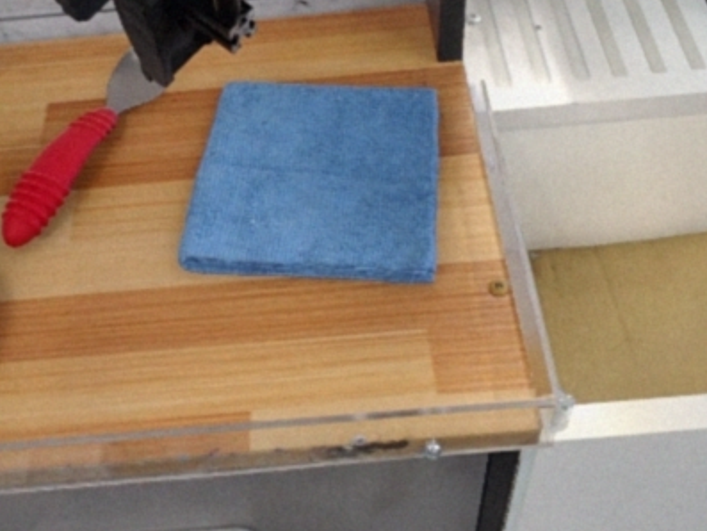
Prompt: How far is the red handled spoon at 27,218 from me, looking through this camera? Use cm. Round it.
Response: roughly 38cm

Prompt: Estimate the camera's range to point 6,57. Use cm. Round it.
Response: roughly 47cm

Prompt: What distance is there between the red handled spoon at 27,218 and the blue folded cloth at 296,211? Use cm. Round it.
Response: roughly 11cm

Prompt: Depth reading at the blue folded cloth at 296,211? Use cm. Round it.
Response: roughly 39cm

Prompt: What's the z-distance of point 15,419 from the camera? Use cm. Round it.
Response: roughly 34cm

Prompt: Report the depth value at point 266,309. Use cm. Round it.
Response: roughly 36cm

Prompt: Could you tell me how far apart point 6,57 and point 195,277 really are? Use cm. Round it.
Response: roughly 18cm

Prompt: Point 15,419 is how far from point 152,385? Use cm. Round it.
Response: roughly 5cm

